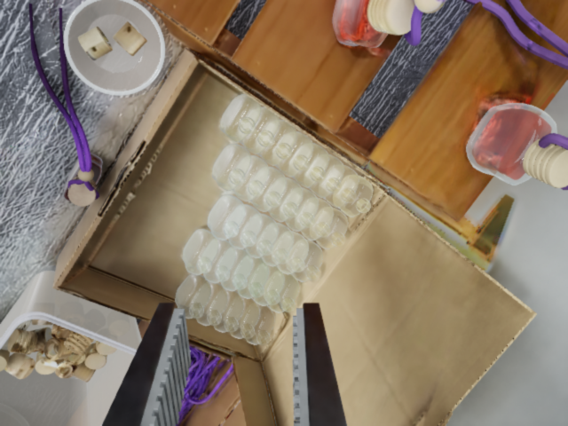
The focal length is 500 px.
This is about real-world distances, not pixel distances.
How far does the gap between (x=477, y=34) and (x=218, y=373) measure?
1.415 ft

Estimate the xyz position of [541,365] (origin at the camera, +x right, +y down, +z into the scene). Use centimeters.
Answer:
(14.7, 8.7, 28.5)

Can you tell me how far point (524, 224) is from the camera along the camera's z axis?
335 mm

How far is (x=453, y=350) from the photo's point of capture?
293mm

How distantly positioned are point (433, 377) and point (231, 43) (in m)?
0.235

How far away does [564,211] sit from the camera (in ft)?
1.039

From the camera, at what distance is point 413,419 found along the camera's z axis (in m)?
0.291

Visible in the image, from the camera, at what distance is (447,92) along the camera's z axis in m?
0.248

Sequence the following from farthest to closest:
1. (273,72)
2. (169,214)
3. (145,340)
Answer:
(169,214), (273,72), (145,340)

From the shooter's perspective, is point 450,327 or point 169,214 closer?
point 450,327

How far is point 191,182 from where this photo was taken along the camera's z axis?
441mm

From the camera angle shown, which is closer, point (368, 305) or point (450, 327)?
point (450, 327)

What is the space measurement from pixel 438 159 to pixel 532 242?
0.364 feet

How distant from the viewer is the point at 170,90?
0.369 metres

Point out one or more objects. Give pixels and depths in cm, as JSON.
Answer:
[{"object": "loose wooden cap", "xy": [19, 342], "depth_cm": 41.3}, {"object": "empty flask", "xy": [243, 116], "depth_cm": 39.1}, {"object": "red perfume bottle", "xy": [491, 143], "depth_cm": 24.8}]

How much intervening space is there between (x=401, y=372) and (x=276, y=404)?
14.5cm

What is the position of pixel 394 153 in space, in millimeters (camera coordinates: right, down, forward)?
(56, -30, 253)

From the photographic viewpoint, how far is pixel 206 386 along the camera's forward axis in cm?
52.2
